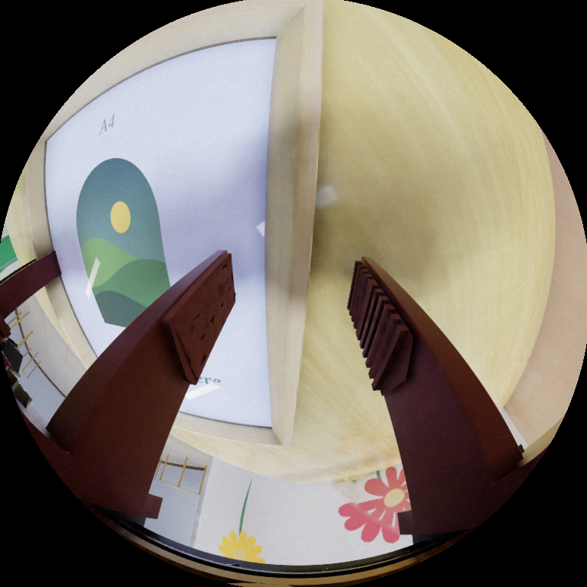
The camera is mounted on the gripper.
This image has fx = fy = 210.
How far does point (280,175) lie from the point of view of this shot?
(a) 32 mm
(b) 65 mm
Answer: (b)
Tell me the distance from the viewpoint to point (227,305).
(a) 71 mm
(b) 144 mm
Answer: (a)
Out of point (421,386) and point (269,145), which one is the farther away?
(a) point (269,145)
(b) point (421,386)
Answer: (a)
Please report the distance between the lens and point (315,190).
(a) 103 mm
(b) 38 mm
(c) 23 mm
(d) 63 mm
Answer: (d)
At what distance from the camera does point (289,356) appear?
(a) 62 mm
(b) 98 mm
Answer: (b)
